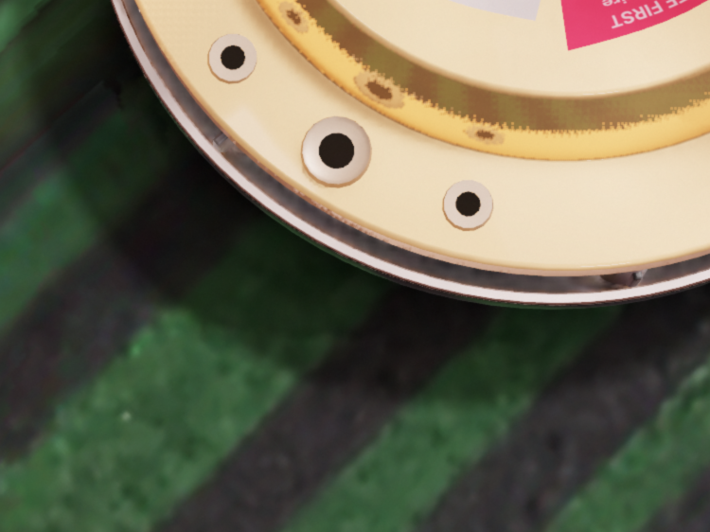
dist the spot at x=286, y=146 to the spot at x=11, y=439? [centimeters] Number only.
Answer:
9.6
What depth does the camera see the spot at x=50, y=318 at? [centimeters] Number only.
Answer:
45.5
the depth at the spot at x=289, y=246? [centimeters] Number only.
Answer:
46.0
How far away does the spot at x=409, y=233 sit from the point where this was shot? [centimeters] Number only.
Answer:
41.0
